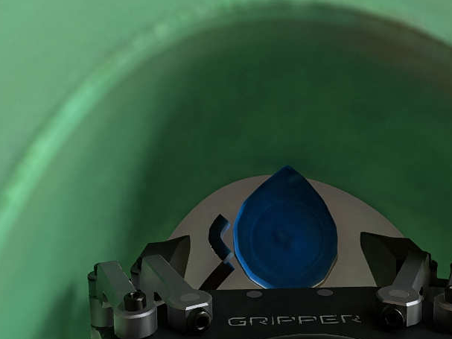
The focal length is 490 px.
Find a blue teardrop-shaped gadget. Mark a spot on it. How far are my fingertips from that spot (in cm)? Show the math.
Where the fingertips would meet: at (274, 233), depth: about 23.5 cm
Blue teardrop-shaped gadget: at (286, 214), depth: about 23.2 cm
Ahead = object depth - fingertip depth = 23.2 - 23.5 = -0.3 cm
Right of the fingertips: about 0.5 cm
Down from the fingertips: about -1.0 cm
Distance = sqrt(ahead^2 + right^2 + down^2) = sqrt((-0.3)^2 + 0.5^2 + (-1.0)^2) = 1.2 cm
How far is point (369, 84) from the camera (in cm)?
16.5
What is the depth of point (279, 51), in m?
0.16
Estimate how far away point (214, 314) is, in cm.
12.8
